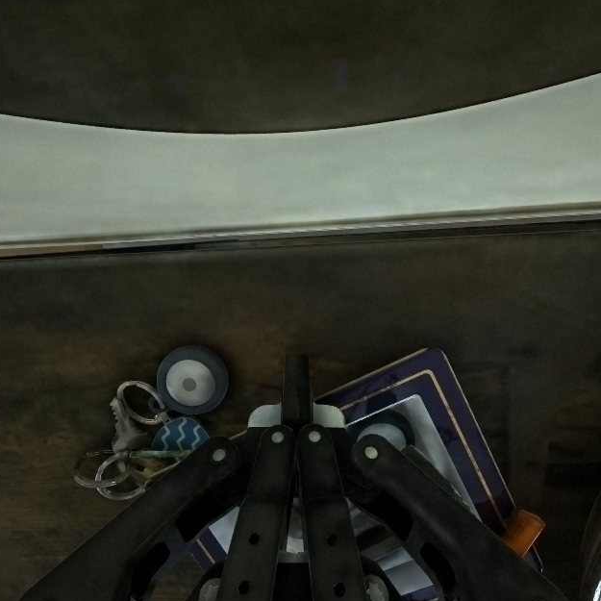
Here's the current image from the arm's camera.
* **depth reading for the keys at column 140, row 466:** 7.1 inches
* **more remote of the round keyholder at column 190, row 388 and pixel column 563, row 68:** pixel column 563, row 68
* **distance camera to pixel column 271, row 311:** 6.3 inches
